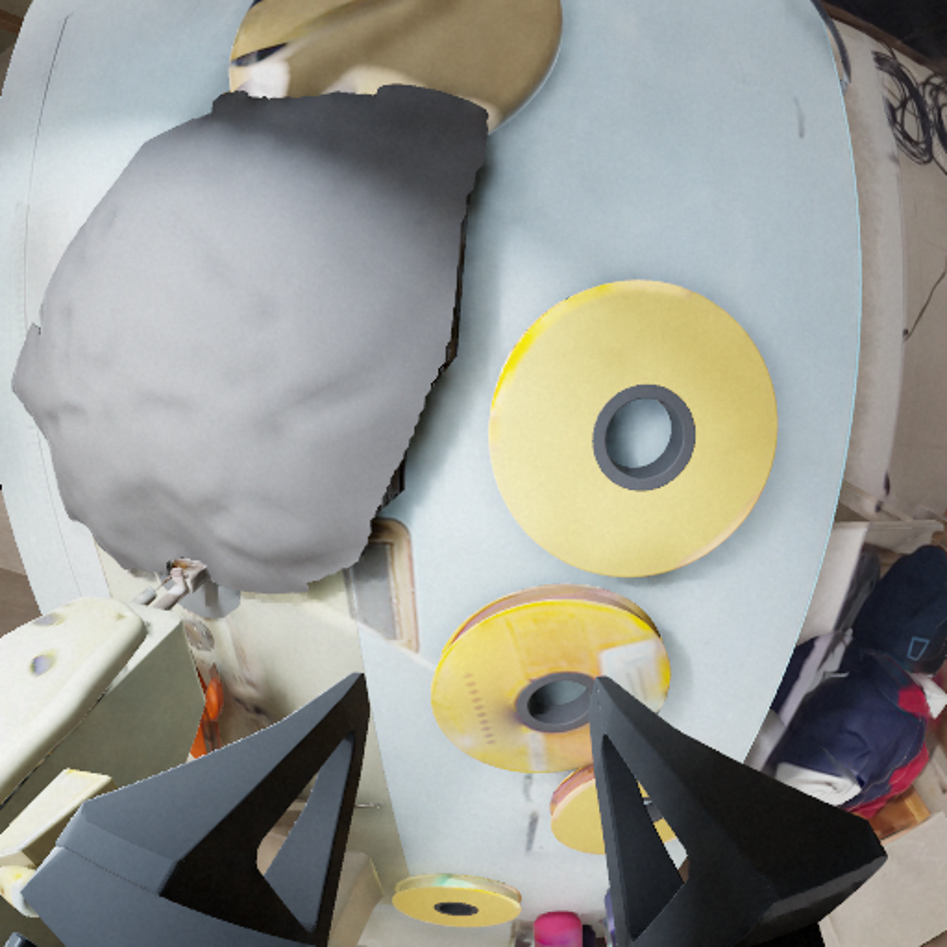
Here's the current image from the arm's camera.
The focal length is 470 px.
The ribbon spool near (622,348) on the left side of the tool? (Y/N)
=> N.
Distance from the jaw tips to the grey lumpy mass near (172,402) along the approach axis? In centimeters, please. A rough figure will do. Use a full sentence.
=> The forward distance from the fingertips along the approach axis to the grey lumpy mass near (172,402) is 8 centimeters.
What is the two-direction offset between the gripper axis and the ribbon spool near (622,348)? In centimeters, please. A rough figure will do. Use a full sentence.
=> In the tool frame, pointing the fingers straight at the ribbon spool near (622,348) calls for a shift of 5 centimeters to the right and 8 centimeters up.
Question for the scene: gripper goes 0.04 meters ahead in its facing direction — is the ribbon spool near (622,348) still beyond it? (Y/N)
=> Y.
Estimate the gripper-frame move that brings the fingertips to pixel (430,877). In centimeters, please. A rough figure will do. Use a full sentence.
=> The TCP reaches pixel (430,877) after a tool-frame translation of 4 centimeters to the left, 35 centimeters down and 10 centimeters forward.
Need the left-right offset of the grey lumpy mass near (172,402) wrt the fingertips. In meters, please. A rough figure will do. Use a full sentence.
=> The off-center distance of the grey lumpy mass near (172,402) from the gripper centerline is 0.13 meters to the left.
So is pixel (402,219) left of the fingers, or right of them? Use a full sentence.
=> To reach pixel (402,219), the hand has to go left.
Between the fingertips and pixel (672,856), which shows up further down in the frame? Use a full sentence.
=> In the frame, pixel (672,856) appears further down.
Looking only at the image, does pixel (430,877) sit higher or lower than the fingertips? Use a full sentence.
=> In the image, pixel (430,877) appears lower than the fingertips.
